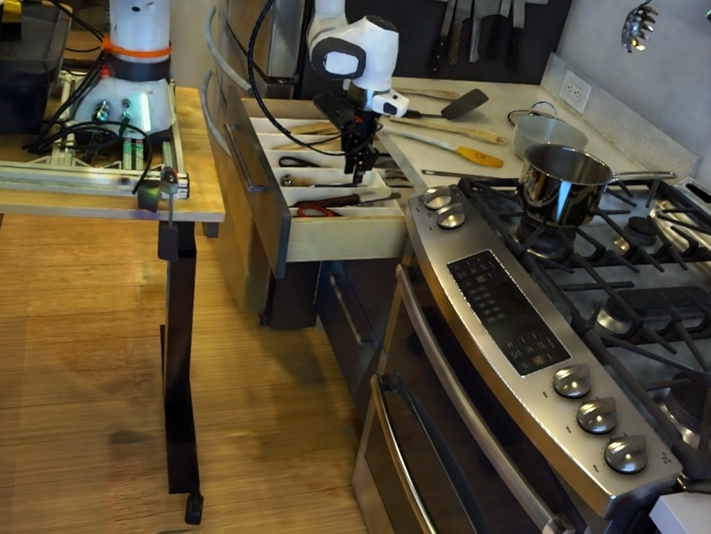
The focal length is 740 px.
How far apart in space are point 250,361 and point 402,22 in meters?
1.13

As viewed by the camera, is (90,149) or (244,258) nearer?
(90,149)

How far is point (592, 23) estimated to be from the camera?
2055 mm

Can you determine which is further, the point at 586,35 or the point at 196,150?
the point at 586,35

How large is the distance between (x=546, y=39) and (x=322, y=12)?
908mm

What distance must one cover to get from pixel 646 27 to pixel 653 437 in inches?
33.01

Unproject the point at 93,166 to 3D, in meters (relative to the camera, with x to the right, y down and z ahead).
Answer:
(-0.503, -0.193, 1.430)

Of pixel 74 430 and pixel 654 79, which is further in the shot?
pixel 74 430

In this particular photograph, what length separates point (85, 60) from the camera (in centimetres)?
171.9

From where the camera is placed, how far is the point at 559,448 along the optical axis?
1018 mm

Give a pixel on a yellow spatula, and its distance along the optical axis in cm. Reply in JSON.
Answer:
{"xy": [471, 156], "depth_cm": 171.4}

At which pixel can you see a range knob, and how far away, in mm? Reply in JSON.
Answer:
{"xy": [618, 457], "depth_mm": 963}

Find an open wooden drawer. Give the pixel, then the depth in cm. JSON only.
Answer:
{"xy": [369, 236], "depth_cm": 158.6}

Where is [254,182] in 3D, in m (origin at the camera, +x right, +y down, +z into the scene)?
(-0.232, -0.193, 1.708)

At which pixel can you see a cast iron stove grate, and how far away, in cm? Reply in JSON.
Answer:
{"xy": [528, 263], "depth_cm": 131.4}

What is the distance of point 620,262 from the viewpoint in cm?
136.2

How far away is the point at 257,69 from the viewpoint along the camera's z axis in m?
2.11

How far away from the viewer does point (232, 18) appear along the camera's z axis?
2265 mm

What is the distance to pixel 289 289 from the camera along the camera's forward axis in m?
2.44

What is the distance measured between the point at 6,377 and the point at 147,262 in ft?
2.33

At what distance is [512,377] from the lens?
112.2 centimetres
